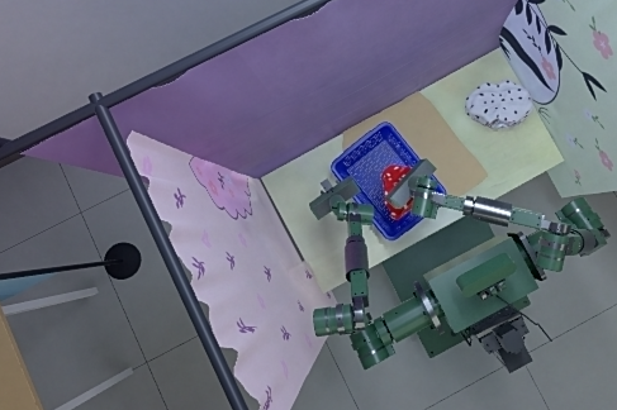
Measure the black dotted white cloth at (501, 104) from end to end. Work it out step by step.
True size ≈ 24.1 cm
Endpoints: (465, 109), (531, 100)
Size in pixels = sqrt((531 - 465)^2 + (109 - 100)^2) = 67 px
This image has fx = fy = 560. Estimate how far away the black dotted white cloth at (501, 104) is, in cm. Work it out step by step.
Depth = focal length * true size / size in pixels = 560 * 24.1 / 67 = 201.4 cm
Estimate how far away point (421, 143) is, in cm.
205.7
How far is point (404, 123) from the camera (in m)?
2.068
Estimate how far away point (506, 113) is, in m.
2.000
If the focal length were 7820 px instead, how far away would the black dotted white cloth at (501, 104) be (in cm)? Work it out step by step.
Depth = focal length * true size / size in pixels = 7820 * 24.1 / 67 = 2812.9 cm
